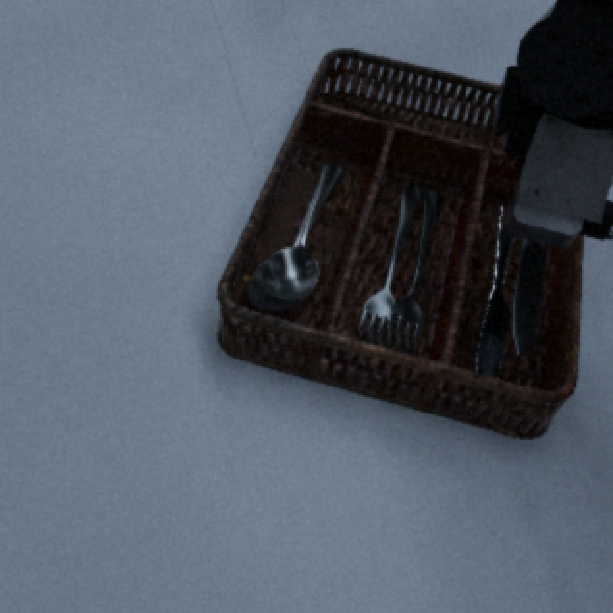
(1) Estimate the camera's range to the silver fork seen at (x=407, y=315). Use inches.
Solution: Approximately 25.6 inches.
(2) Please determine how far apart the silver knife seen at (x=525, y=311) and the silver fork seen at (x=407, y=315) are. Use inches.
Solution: approx 3.6 inches
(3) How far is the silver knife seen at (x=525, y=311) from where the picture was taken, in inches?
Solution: It's about 23.2 inches away.
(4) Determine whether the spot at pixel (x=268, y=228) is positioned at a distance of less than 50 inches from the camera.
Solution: Yes
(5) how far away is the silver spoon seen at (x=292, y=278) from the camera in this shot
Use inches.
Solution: That's 25.6 inches.
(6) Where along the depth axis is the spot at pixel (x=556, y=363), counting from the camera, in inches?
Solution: Somewhere near 24.8 inches.
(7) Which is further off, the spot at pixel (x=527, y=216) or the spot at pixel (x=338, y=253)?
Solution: That would be the spot at pixel (x=338, y=253).
